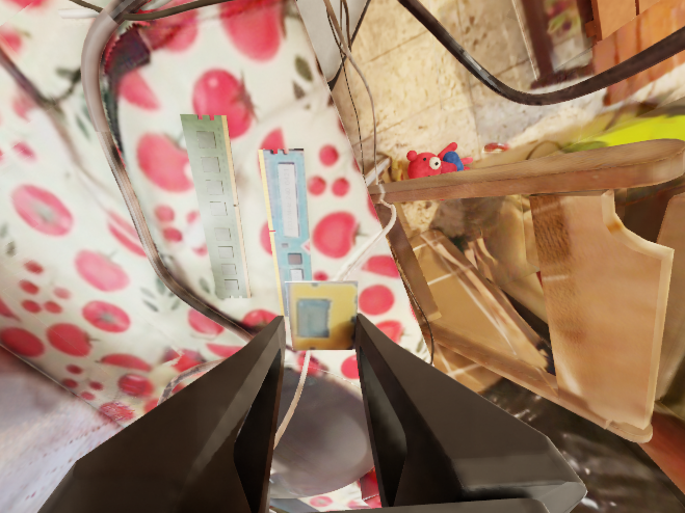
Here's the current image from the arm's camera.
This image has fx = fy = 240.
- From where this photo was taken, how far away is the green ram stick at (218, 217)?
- 16.4 centimetres
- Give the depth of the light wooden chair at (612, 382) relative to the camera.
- 31.7 centimetres
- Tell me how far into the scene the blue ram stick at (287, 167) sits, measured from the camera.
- 15.5 centimetres
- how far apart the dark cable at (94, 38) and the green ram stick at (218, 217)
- 10.4 centimetres
